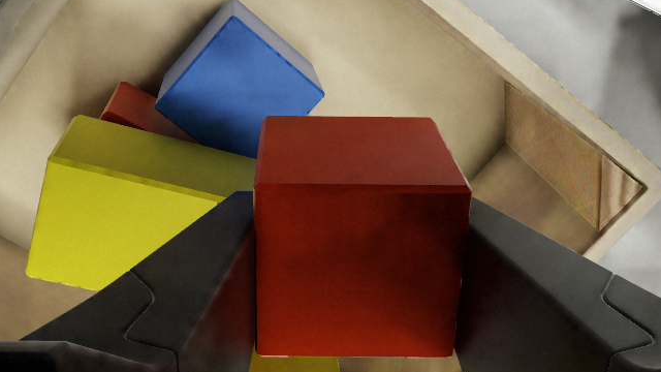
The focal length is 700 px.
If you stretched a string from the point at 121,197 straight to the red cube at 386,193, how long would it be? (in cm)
6.9
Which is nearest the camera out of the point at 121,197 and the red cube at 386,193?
red cube at 386,193
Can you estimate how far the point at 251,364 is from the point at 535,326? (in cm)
11.4
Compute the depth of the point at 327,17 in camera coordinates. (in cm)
18.6
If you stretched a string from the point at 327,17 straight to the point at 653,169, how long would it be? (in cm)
8.7
